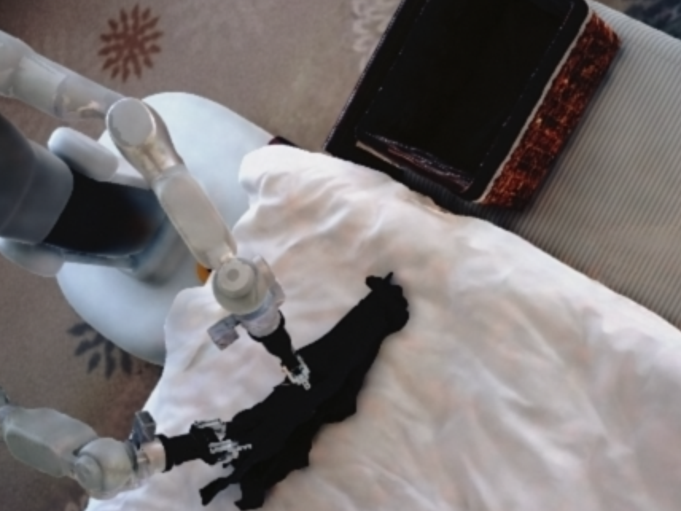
> how far away is the surface at (349, 48) from the camera in this shot
Don't use digits.
seventeen feet
> Find the distance between the surface at (131, 217) and the camera. Don't use digits.
sixteen feet
> The rectangular basket @ (525, 72): more than 30 feet from the lens or not? Write 1 for yes and 0 for no.
0
> Let me know whether the surface at (505, 331) is farther from the camera than 6 feet. Write 1 for yes and 0 for no.
1
> The surface at (330, 223) — depth? Don't use digits.
fifteen feet
> Work out how far the surface at (643, 276) is from the camera's viewpoint. Don't use digits.
fourteen feet
